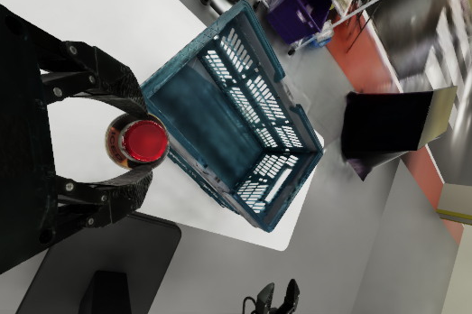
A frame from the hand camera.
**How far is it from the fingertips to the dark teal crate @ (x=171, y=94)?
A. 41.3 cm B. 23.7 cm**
A. 41.3 cm

